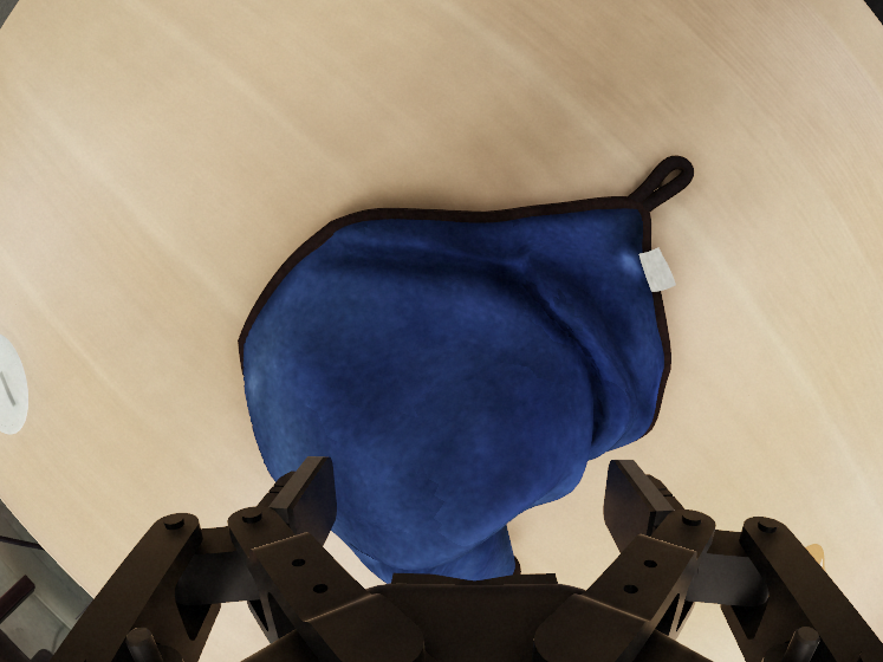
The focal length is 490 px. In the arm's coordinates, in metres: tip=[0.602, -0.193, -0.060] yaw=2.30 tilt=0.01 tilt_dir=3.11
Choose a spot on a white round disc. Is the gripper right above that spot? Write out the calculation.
White round disc: pixel (8, 416)
Where the gripper would land: (470, 473)
Error right in the picture ≈ -0.326 m
Error up in the picture ≈ -0.013 m (measured in the arm's xy plane; from this camera angle, the point appears above the landing spot)
Picture right, in the arm's axes = (cos(yaw), sin(yaw)) = (cos(2.30), sin(2.30)) = (-0.666, 0.746)
Picture up, in the arm's axes = (-sin(yaw), cos(yaw)) = (-0.746, -0.666)
Move = error right × picture right + error up × picture up = -0.326 × (-0.666, 0.746) + (-0.013) × (-0.746, -0.666) = (0.227, -0.235) m
Target = tip + move = (0.602, -0.193) + (0.227, -0.235) = (0.829, -0.428) m
Length of the move = √(0.227² + (-0.235)²) = 0.327 m
Lined up (within 0.02 m)? 0.327 ≥ 0.02, so no
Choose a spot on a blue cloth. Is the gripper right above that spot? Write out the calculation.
Blue cloth: pixel (361, 343)
Where the gripper would land: (470, 473)
Error right in the picture ≈ -0.044 m
Error up in the picture ≈ 0.036 m
Picture right, in the arm's axes = (cos(yaw), sin(yaw)) = (cos(2.30), sin(2.30)) = (-0.666, 0.746)
Picture up, in the arm's axes = (-sin(yaw), cos(yaw)) = (-0.746, -0.666)
Move = error right × picture right + error up × picture up = -0.044 × (-0.666, 0.746) + 0.036 × (-0.746, -0.666) = (0.002, -0.057) m
Target = tip + move = (0.602, -0.193) + (0.002, -0.057) = (0.604, -0.250) m
Length of the move = √(0.002² + (-0.057)²) = 0.057 m
Lined up (within 0.02 m)? 0.057 ≥ 0.02, so no
